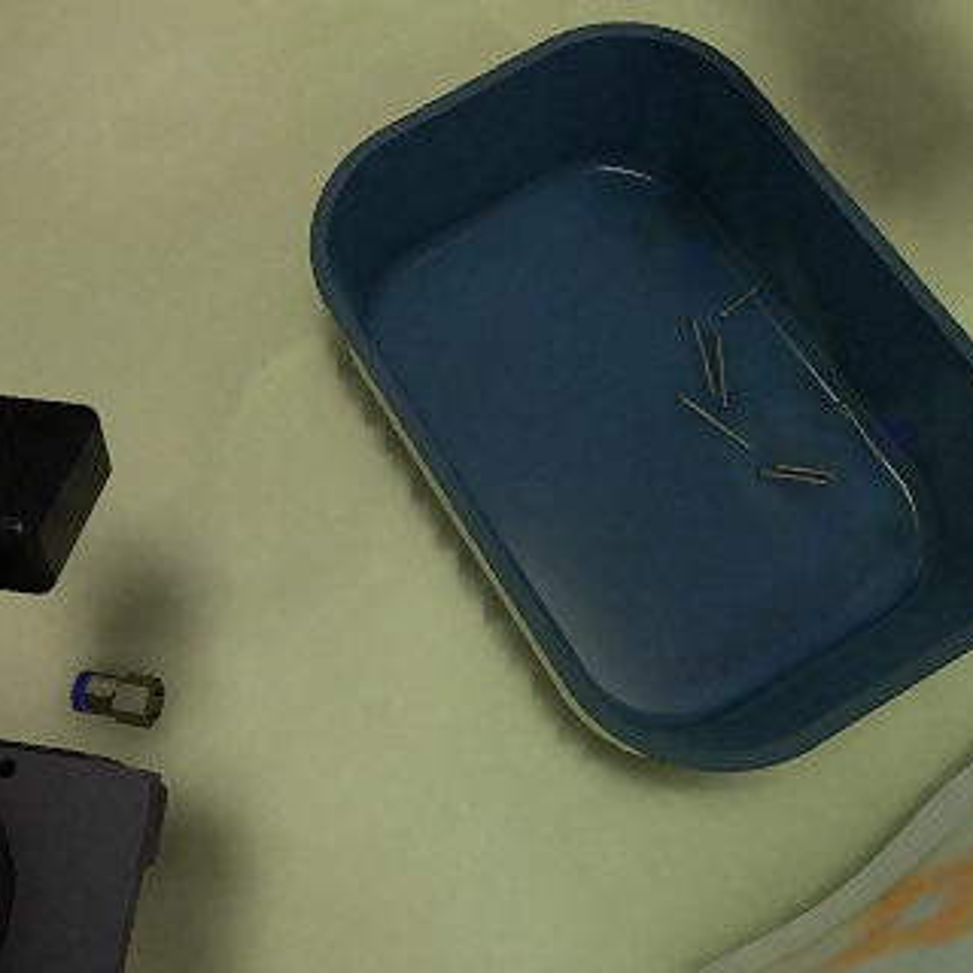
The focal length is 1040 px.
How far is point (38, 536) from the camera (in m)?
0.213
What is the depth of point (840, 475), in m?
0.377
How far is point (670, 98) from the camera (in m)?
0.385
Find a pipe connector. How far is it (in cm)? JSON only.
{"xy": [144, 709], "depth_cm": 35.8}
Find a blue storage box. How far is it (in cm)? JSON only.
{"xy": [478, 323], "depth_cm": 40.5}
